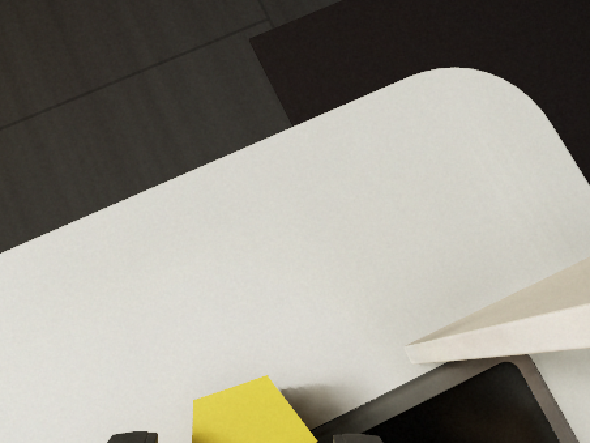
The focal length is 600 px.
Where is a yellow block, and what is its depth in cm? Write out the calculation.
Pixel: (251, 437)
Endpoints: (191, 439), (315, 439)
Size in the image = 315 - 191 = 124 px
Real size ~ 3.7 cm
Distance from the camera = focal length * real size / size in the image = 600 * 3.7 / 124 = 17.9 cm
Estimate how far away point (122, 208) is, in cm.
24.1
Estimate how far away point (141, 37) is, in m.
0.88
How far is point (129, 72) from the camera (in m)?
0.87
